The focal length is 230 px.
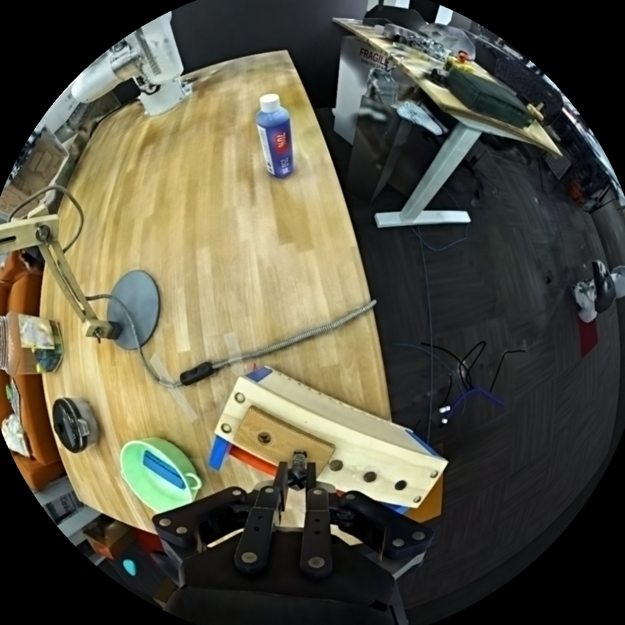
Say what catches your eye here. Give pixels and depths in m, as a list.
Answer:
- wooden block (249, 428): 0.187 m
- bolt (298, 458): 0.169 m
- tape (189, 411): 0.311 m

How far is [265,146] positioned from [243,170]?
4.01 inches

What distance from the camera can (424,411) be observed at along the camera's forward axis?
3.380 ft

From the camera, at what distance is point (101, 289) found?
0.341 metres

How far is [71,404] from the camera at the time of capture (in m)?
0.252

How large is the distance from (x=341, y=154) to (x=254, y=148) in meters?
1.143

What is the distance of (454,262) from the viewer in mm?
1142

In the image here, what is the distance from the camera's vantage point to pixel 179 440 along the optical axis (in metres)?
0.304

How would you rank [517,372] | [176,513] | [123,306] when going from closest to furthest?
1. [176,513]
2. [123,306]
3. [517,372]

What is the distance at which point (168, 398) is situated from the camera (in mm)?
314

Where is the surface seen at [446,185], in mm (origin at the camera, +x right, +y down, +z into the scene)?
(919, -869, 1221)

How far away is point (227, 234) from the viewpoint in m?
0.352

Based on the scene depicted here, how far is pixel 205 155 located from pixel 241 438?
525mm

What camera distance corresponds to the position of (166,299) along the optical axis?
33.7cm

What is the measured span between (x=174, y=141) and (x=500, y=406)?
1958mm

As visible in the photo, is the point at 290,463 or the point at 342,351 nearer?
the point at 290,463

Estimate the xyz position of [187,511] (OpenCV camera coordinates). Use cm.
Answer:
(-6.2, 9.9, 7.2)

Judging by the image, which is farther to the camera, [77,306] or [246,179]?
[246,179]
